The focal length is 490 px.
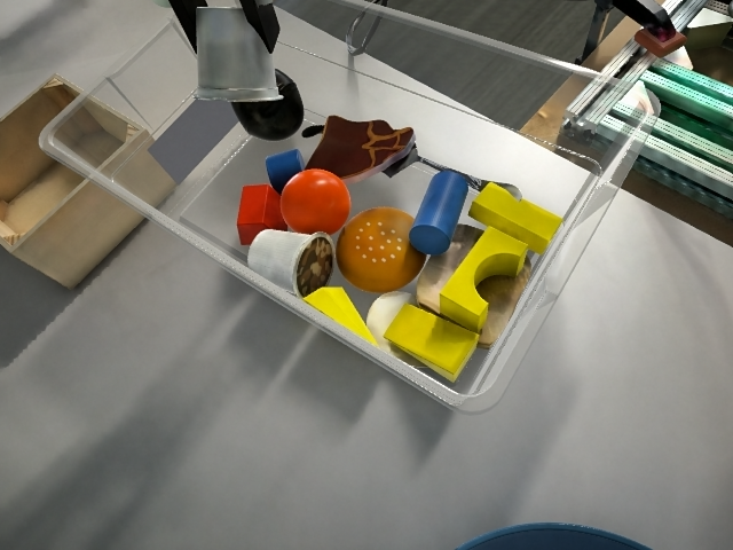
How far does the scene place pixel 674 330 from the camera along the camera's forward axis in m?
0.310

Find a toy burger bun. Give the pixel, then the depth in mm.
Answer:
(389,256), 338 mm

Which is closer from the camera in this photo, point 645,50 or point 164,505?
point 164,505

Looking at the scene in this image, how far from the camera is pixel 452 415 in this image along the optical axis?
0.308 metres

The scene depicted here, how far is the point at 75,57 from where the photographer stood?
53.6 cm

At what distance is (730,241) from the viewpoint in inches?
18.18

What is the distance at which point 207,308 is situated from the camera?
37.0 cm

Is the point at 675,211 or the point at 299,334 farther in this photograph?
the point at 675,211

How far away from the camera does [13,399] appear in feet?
1.187

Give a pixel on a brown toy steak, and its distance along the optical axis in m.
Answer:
(353, 143), 0.380 m

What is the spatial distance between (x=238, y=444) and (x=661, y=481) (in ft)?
0.839

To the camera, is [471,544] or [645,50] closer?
[471,544]

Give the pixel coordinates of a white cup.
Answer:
(246, 65)

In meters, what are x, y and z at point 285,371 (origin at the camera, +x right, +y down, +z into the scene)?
(-0.056, 0.067, 0.338)

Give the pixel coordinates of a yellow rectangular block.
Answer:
[439, 342]

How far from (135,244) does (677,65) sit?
0.566m

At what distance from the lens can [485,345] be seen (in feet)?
1.006

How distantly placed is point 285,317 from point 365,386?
8.0 cm

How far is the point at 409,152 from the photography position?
374 millimetres

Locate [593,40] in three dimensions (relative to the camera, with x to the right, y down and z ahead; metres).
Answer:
(0.280, -0.288, 0.597)

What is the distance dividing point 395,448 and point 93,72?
499mm
